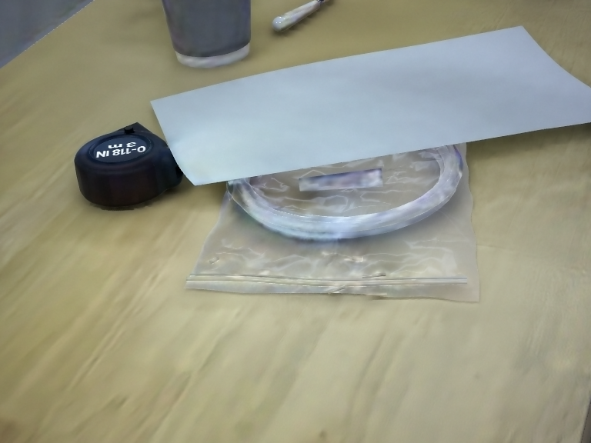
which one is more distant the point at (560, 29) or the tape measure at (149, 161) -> The point at (560, 29)
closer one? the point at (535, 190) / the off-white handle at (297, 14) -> The point at (535, 190)
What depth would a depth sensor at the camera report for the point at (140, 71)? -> Roughly 0.908 meters
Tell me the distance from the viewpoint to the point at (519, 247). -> Roughly 0.646 meters
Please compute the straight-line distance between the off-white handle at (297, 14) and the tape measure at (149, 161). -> Roughly 0.297 meters
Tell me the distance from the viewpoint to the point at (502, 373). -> Roughly 0.552 meters
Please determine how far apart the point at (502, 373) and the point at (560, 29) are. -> Roughly 0.435 meters
